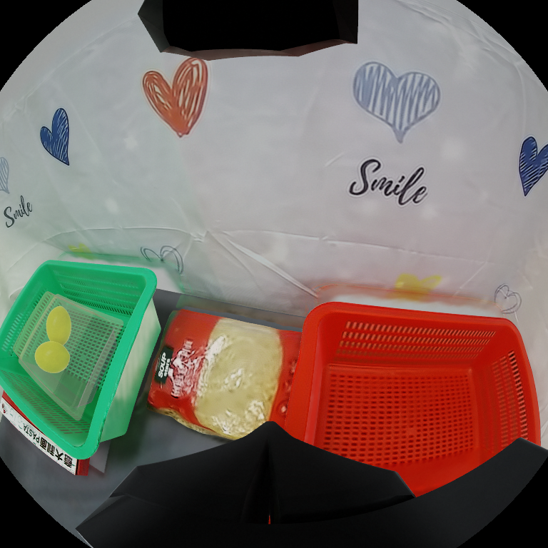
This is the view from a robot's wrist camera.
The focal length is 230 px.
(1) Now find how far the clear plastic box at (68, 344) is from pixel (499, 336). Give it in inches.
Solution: 23.8 inches
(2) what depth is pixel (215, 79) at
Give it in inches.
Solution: 5.6 inches
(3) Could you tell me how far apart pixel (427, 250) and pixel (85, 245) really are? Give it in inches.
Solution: 21.9 inches
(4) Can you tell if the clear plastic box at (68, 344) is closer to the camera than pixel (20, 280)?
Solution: yes
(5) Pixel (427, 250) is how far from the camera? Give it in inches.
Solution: 9.2 inches
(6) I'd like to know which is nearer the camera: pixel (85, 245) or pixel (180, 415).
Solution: pixel (180, 415)
